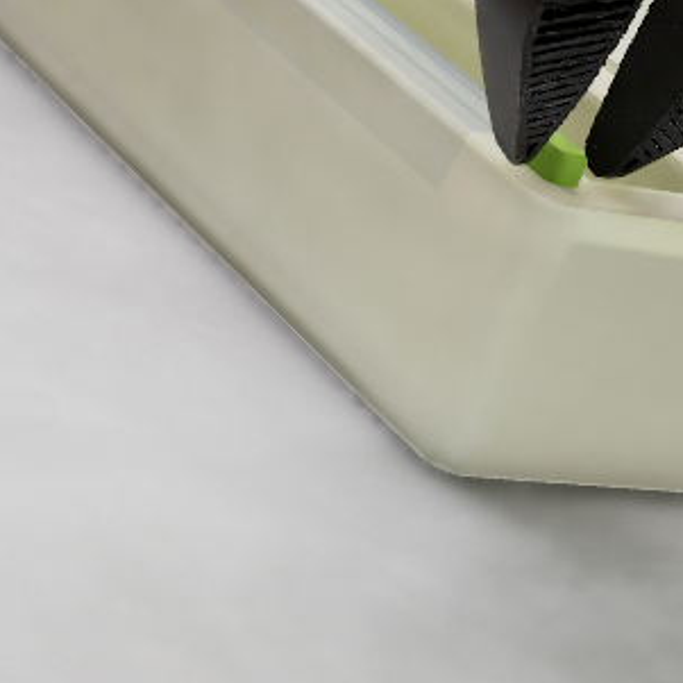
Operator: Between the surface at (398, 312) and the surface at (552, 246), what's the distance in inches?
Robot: 2 inches
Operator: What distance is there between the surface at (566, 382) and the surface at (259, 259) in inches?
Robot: 4 inches
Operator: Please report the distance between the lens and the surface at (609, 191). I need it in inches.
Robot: 31 inches
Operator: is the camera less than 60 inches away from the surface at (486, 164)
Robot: yes
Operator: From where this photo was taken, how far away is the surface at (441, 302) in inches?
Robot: 31 inches
